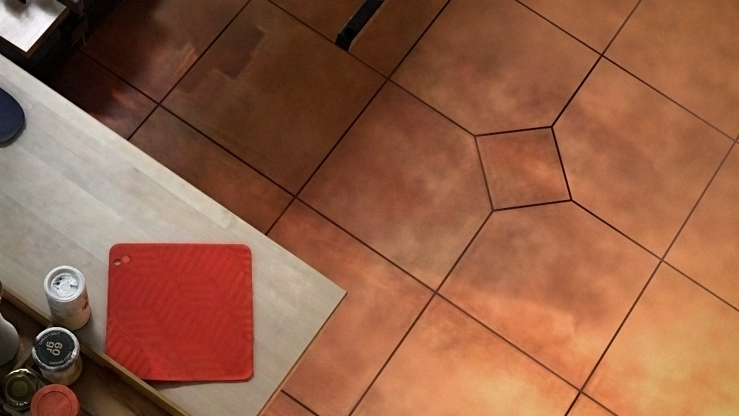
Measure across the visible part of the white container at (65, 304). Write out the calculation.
True size ≈ 4.9 cm
Edge pixels: (47, 302), (87, 294)
Apparent size = √((87 - 47)² + (302 - 294)²) = 41 px
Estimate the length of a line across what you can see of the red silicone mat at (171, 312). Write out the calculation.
True size ≈ 18.8 cm
Edge pixels: (106, 312), (252, 312)
Apparent size = 252 - 106 = 146 px
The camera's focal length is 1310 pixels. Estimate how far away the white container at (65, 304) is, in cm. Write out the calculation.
Distance = focal length · true size / apparent size = 1310 · 4.9 / 41 = 156.6 cm
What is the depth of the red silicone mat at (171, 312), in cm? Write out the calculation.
Distance = focal length · true size / apparent size = 1310 · 18.8 / 146 = 168.7 cm
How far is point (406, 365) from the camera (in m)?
2.693
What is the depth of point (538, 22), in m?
3.062
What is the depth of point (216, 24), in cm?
294.6
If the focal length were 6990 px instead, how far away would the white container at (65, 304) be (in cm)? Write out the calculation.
Distance = focal length · true size / apparent size = 6990 · 4.9 / 41 = 835.4 cm
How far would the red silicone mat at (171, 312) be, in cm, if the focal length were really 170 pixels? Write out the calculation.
Distance = focal length · true size / apparent size = 170 · 18.8 / 146 = 21.9 cm
